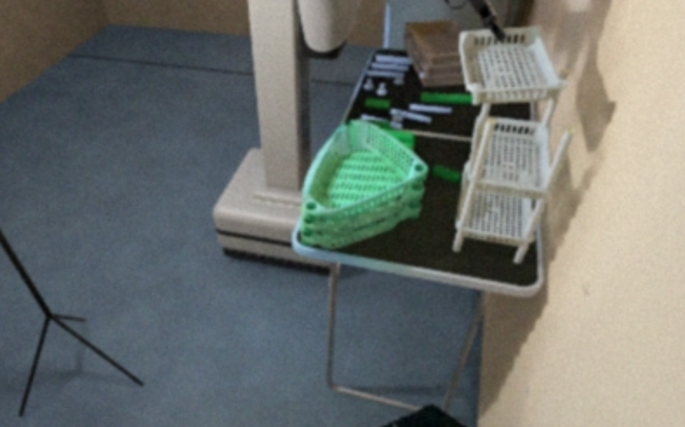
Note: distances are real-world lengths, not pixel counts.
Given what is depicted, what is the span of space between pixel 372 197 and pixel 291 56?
753 mm

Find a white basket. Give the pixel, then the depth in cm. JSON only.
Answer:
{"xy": [465, 47], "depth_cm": 121.7}

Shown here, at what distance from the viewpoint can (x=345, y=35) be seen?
164.1cm

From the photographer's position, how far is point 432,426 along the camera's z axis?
4.134 ft

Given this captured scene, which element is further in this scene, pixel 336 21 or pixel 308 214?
pixel 336 21

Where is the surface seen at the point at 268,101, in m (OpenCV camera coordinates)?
(-0.270, -0.401, 1.829)

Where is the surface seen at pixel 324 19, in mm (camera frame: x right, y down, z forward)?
(-61, -573, 1552)

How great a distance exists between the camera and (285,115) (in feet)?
6.075

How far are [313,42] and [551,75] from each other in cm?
78.5

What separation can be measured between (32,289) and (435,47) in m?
1.636

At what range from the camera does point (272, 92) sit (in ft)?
5.920

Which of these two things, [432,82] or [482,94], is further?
[432,82]

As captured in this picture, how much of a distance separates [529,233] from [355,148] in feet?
1.686

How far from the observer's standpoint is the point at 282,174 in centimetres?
203.0

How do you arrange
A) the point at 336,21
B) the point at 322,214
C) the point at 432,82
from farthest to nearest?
the point at 432,82
the point at 336,21
the point at 322,214

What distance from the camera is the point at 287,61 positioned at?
67.64 inches

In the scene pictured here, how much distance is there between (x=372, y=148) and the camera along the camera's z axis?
142.5 centimetres

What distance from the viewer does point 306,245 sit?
1.234 meters
